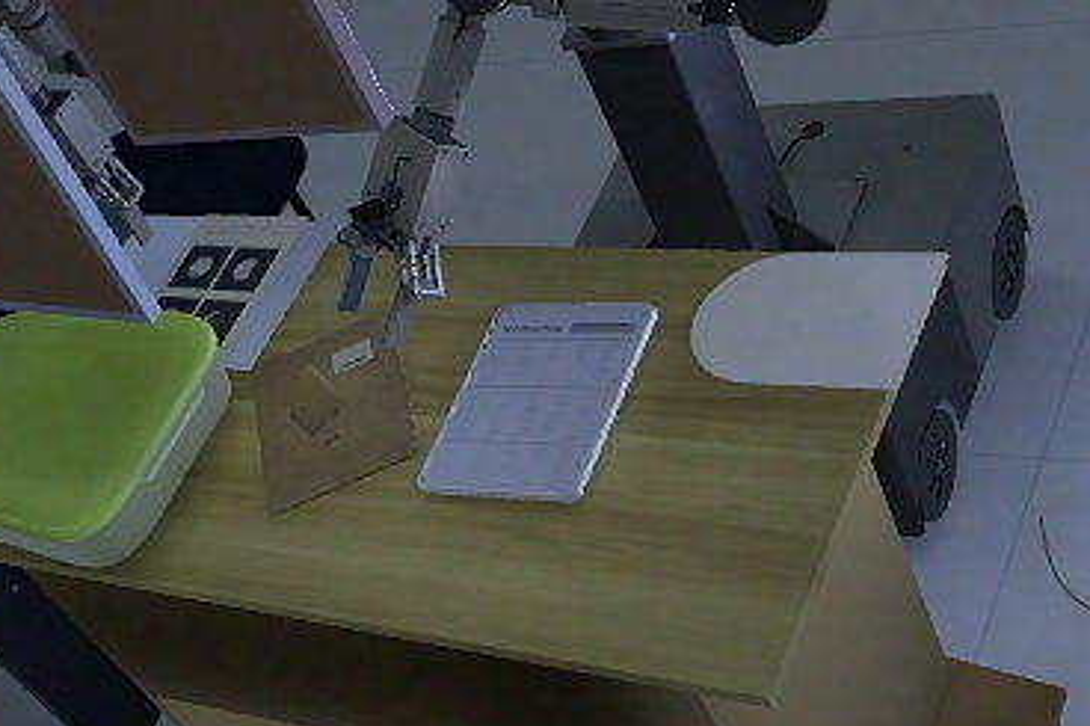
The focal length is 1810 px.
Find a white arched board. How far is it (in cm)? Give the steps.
Position in the image: (762, 315)
Edge pixels: (693, 321), (924, 321)
Apparent size = 924 - 693 = 231 px
Physical size ≈ 20.4 cm
Distance from the camera = focal length · physical size / apparent size = 1810 · 20.4 / 231 = 159.8 cm
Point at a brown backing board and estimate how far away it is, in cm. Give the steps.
Position in the image: (339, 395)
Edge pixels: (261, 441), (405, 380)
Apparent size = √((405 - 261)² + (441 - 380)²) = 156 px
Physical size ≈ 15.8 cm
Distance from the camera = focal length · physical size / apparent size = 1810 · 15.8 / 156 = 183.3 cm
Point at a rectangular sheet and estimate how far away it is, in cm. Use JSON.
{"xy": [555, 360], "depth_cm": 165.9}
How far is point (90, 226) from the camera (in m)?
1.219
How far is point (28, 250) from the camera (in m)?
1.281
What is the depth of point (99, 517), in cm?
172.0
